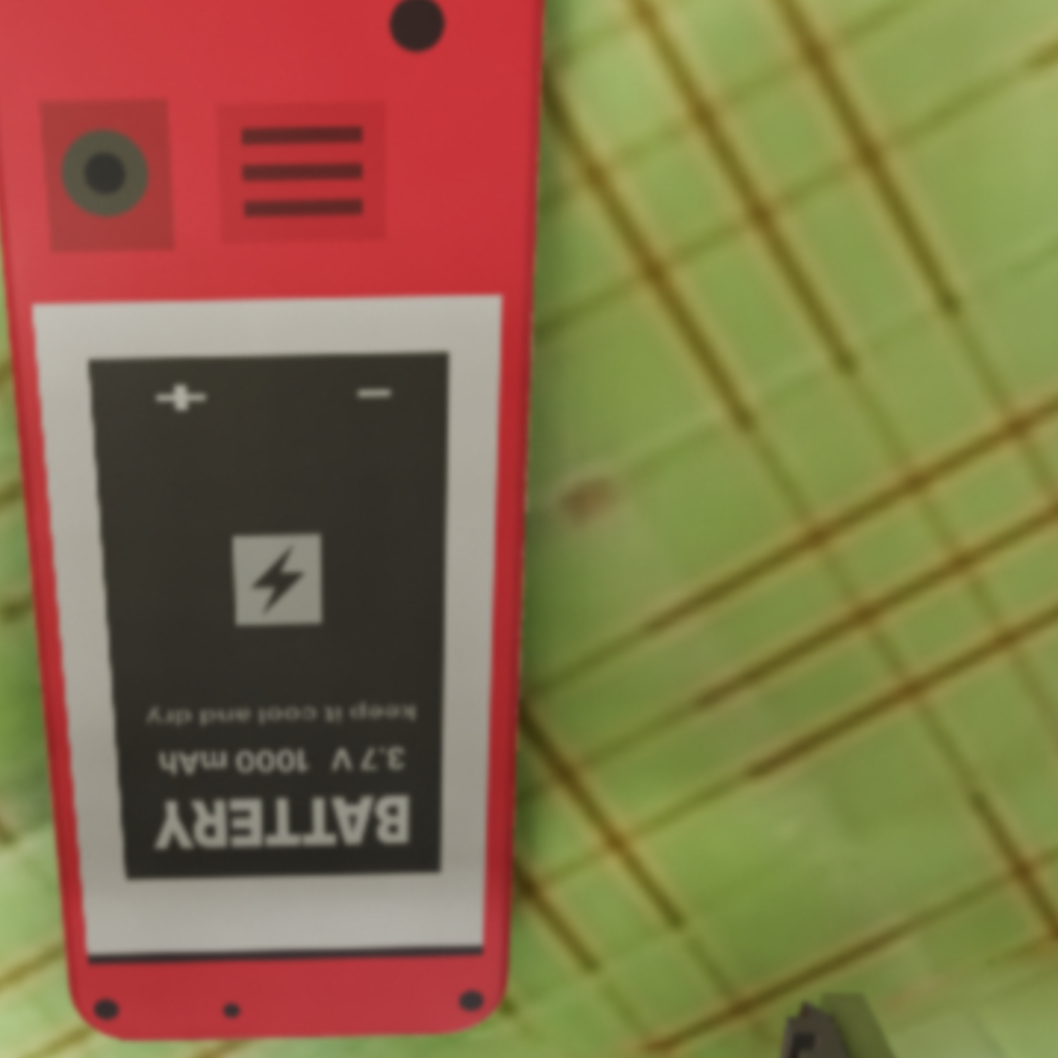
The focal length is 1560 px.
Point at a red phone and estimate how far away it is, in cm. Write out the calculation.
Position in the image: (269, 269)
Opposite edges: (21, 473), (527, 464)
Span in the image = sqrt((527 - 21)^2 + (473 - 464)^2) = 506 px
Real span: about 4.5 cm
Distance from the camera = focal length * real span / span in the image = 1560 * 4.5 / 506 = 13.9 cm
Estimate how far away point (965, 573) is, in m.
0.160
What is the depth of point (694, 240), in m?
0.146
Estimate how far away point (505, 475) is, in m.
0.141
